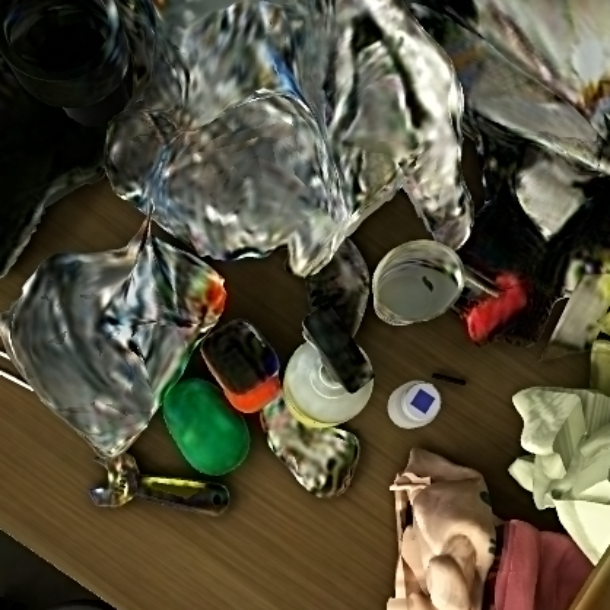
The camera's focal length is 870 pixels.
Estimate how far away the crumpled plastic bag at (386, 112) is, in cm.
70.8
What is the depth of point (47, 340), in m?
0.665
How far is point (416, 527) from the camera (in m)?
0.706
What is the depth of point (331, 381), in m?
0.602
